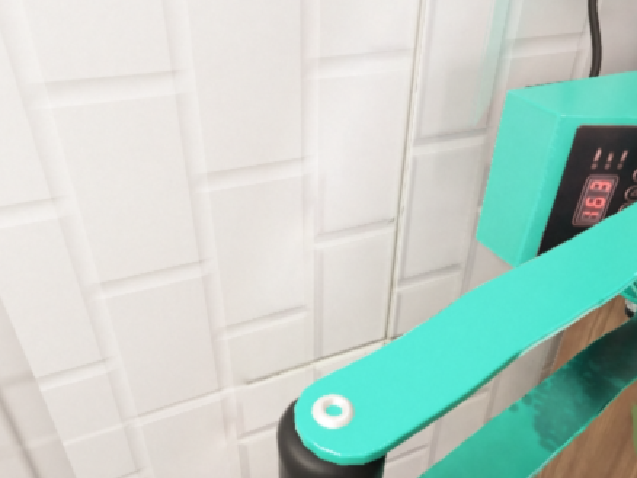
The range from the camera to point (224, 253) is 441 millimetres.
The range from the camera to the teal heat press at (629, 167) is 301 millimetres.
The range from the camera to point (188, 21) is 341 millimetres.
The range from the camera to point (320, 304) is 517 millimetres.
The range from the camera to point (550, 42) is 468 millimetres.
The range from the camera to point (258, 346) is 511 millimetres.
